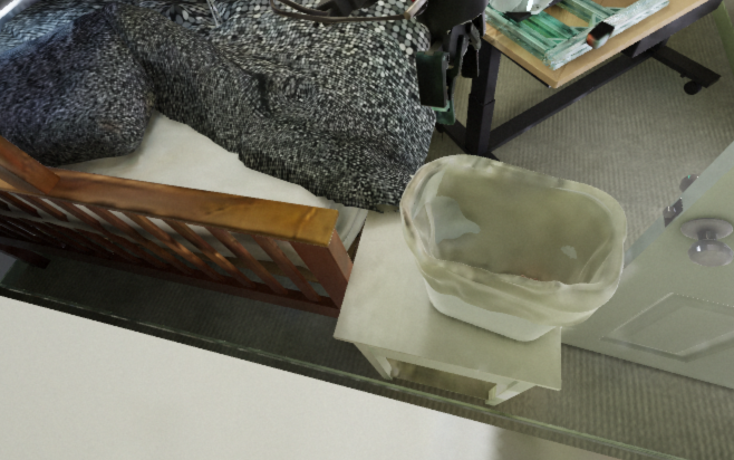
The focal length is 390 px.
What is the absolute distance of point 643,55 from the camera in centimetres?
166.4

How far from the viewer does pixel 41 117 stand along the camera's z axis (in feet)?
3.099

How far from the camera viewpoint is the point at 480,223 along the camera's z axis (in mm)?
662

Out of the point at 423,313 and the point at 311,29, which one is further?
the point at 311,29

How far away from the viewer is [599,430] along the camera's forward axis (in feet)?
3.954

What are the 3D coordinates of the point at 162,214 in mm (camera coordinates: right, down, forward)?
(-356, -31, 685)

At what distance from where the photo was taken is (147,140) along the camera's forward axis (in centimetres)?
104.0

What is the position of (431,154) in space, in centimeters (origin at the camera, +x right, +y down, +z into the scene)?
(29.6, -35.5, 173.7)

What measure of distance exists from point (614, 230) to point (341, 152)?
1.851 feet

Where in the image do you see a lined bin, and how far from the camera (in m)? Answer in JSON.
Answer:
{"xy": [485, 229], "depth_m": 0.668}

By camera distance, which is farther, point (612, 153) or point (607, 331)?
point (612, 153)

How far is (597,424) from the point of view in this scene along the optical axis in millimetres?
1212

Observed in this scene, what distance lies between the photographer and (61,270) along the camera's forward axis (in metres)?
1.753

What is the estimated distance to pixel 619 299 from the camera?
910 millimetres

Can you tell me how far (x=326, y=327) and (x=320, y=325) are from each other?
0.023 m

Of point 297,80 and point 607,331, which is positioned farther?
point 607,331

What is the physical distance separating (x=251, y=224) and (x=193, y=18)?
0.988 m

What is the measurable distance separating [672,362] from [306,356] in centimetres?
113.8
